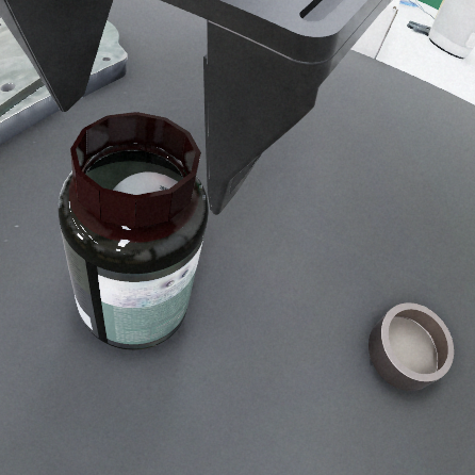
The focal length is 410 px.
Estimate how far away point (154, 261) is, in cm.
14.6
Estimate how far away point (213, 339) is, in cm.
22.1
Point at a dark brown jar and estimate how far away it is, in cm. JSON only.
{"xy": [133, 214], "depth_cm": 13.4}
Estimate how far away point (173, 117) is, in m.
0.351
